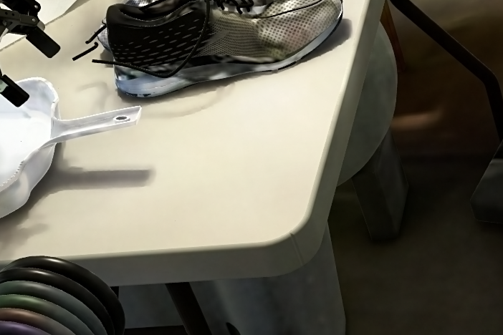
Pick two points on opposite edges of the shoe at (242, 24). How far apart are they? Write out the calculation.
Real size ≈ 28.1 cm
Opposite edges: (111, 52), (342, 3)
Size in the image = sqrt((342 - 111)^2 + (52 - 3)^2) = 236 px
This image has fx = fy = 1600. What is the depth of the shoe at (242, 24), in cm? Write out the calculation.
Depth = focal length * real size / size in the image = 1600 * 28.1 / 236 = 190.5 cm
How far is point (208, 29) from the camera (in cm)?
189.4
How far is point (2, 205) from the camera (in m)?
1.823
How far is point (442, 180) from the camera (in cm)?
300.4
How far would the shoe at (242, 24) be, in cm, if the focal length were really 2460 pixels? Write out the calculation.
Depth = focal length * real size / size in the image = 2460 * 28.1 / 236 = 292.9 cm
